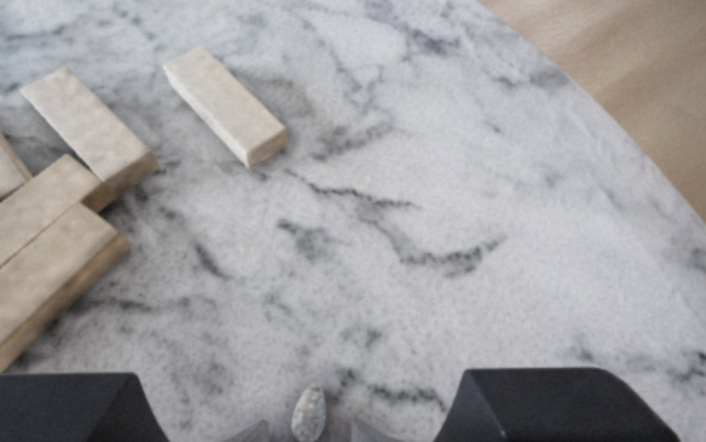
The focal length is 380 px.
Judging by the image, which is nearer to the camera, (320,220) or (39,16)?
(320,220)

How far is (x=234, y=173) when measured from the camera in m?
0.20

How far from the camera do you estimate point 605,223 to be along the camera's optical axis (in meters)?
0.21

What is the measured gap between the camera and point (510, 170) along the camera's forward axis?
216 mm

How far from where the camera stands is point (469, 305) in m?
0.18

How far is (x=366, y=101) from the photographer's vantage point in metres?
0.23

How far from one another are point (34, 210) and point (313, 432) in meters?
0.15

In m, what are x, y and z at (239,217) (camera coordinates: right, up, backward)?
(-0.056, 0.002, -0.184)

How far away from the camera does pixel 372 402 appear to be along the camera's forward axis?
155mm

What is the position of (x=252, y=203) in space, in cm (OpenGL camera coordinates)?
(-5.0, 0.9, -18.8)

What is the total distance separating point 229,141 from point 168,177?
0.117 ft

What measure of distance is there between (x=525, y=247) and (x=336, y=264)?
0.10 metres

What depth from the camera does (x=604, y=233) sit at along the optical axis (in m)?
0.20

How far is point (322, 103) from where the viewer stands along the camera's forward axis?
0.22 m

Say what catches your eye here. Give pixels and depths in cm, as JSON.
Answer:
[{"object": "wooden block", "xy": [27, 285], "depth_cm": 14.4}]

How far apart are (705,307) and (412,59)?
0.20m

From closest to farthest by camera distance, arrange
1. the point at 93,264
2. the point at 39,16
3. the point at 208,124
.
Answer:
the point at 93,264 < the point at 208,124 < the point at 39,16

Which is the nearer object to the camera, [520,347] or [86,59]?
[520,347]
